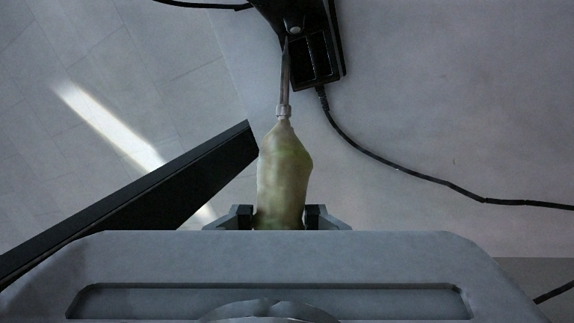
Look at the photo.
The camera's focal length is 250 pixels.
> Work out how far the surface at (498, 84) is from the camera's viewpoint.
25.9 centimetres
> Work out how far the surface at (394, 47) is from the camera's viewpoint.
27.7 centimetres
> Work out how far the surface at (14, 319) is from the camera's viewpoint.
7.7 centimetres
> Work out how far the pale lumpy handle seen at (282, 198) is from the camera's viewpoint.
16.7 centimetres
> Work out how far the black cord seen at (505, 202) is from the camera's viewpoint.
23.9 centimetres
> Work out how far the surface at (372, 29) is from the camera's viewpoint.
27.7 centimetres
